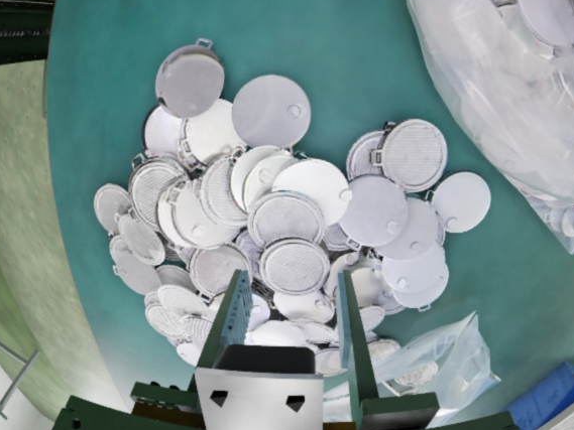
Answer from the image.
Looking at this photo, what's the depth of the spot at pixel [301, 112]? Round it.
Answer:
0.15 metres
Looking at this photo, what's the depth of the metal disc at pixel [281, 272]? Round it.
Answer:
0.17 metres
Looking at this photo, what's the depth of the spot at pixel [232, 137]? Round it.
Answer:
0.16 metres
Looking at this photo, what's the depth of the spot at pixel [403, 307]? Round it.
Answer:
0.20 metres
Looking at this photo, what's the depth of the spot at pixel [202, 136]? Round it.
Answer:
0.16 metres
